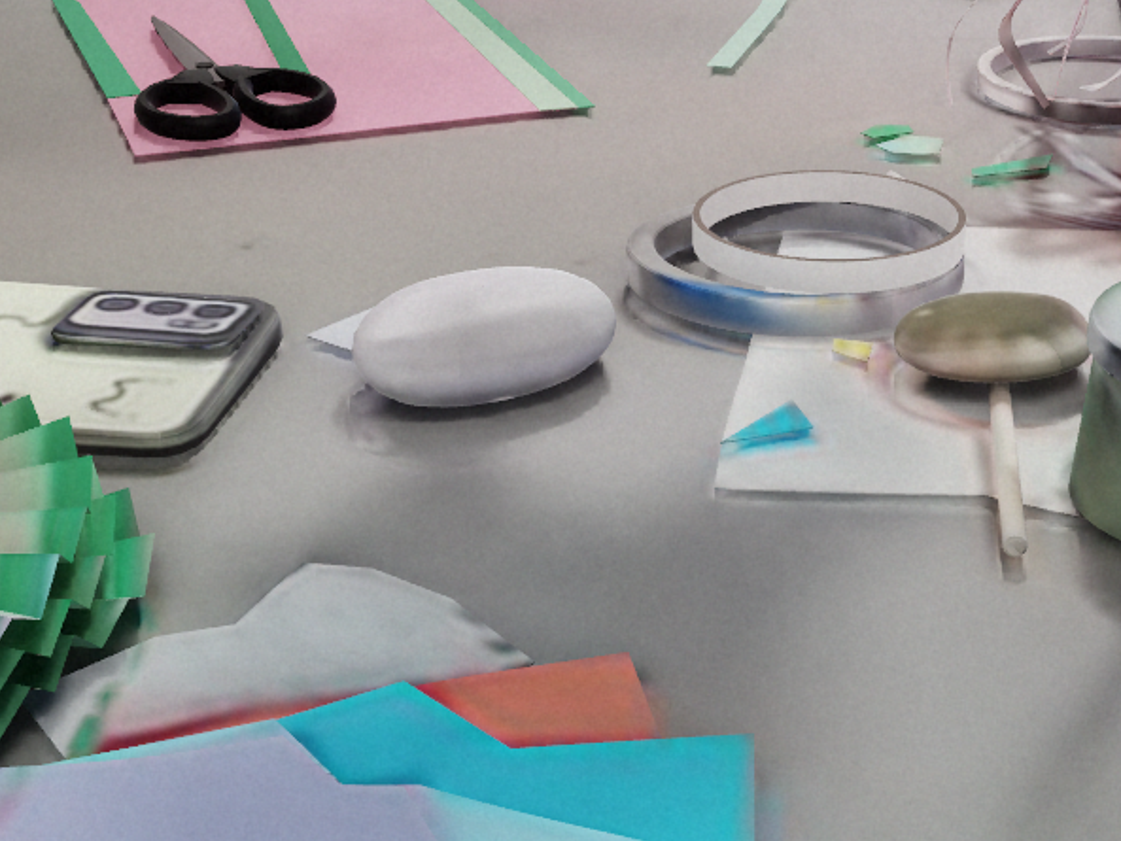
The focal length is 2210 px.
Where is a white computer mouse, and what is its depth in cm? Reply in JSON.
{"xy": [486, 350], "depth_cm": 51.0}
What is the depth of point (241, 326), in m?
0.54
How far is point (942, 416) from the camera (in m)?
0.52
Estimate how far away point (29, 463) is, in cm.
43.4
